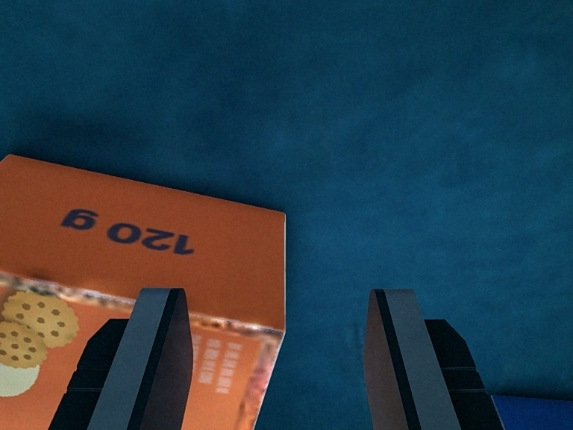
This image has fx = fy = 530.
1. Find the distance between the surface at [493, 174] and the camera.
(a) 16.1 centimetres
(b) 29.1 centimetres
a
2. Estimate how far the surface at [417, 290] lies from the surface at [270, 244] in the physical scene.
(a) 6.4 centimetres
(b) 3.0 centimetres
a
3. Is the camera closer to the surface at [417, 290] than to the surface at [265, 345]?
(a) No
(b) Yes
a
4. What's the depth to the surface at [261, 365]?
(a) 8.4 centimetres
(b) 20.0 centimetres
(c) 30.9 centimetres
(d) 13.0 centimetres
d
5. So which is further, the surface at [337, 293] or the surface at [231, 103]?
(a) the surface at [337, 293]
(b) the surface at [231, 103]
a
